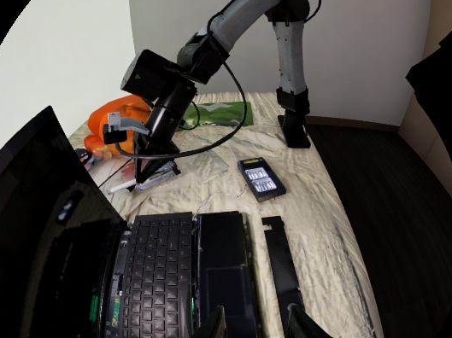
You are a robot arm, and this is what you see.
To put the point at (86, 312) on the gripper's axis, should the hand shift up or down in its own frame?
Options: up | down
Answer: down
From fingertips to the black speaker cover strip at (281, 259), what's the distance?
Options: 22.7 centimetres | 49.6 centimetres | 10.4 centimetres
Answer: 22.7 centimetres
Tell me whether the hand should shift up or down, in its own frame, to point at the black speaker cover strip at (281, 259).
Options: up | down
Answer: down
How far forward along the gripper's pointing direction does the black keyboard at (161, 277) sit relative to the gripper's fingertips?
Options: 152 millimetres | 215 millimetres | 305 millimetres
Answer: 152 millimetres
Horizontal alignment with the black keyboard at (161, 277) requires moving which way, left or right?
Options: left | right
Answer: left
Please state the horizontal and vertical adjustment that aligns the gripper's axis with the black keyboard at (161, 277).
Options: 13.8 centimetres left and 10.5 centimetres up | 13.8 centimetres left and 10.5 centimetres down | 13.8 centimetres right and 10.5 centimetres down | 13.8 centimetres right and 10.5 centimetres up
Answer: 13.8 centimetres left and 10.5 centimetres down
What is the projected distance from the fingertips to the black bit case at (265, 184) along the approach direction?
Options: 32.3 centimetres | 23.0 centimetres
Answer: 32.3 centimetres
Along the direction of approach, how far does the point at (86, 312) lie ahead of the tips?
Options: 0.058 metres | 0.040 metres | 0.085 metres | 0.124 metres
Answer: 0.058 metres
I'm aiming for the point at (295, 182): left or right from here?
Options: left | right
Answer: right
